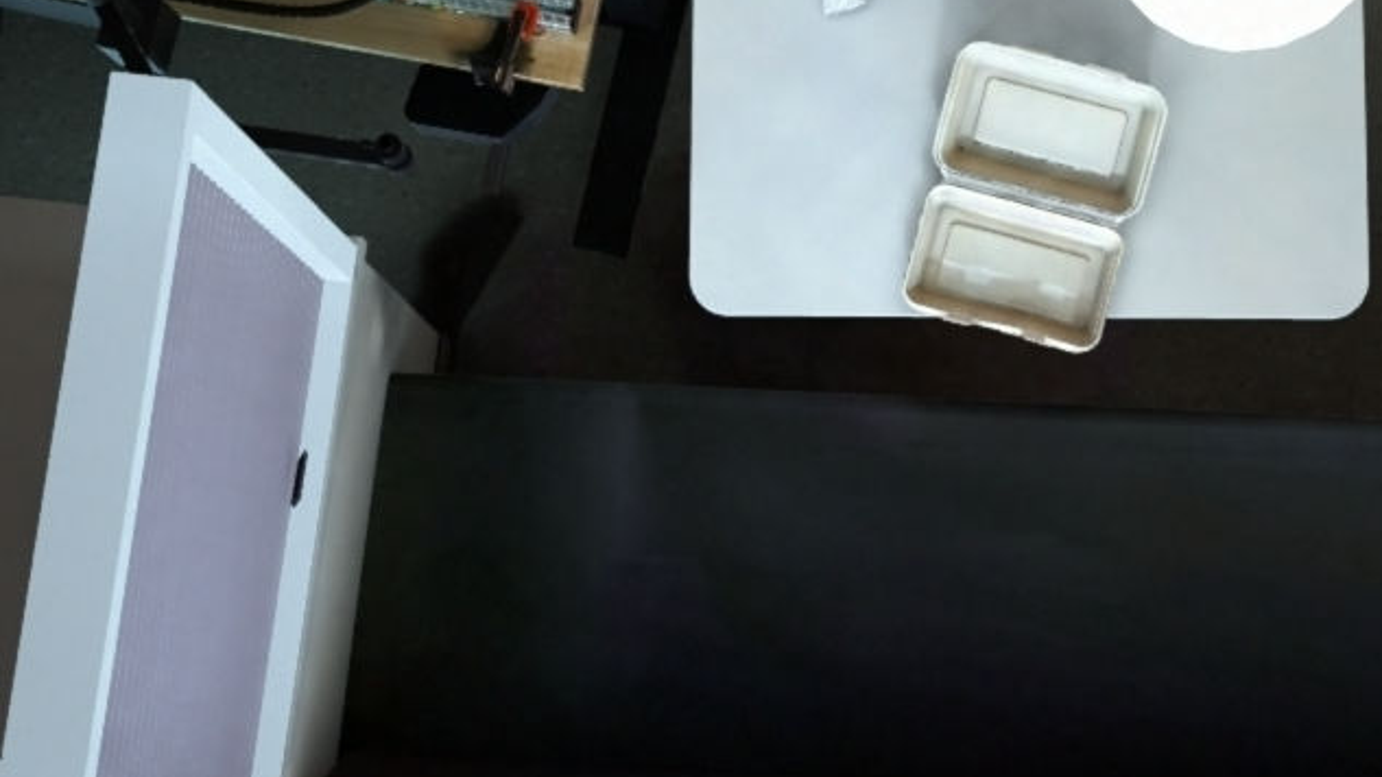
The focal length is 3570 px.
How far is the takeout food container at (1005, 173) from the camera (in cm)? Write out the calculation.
Actual size ≈ 30.7 cm
Opposite edges: (997, 329), (1067, 61)
Size in the image = sqrt((1067 - 997)^2 + (329 - 61)^2) = 277 px
Depth = focal length * actual size / size in the image = 3570 * 30.7 / 277 = 395.7 cm
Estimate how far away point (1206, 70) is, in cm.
402.9
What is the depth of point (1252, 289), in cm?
398.5
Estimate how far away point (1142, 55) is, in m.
4.03
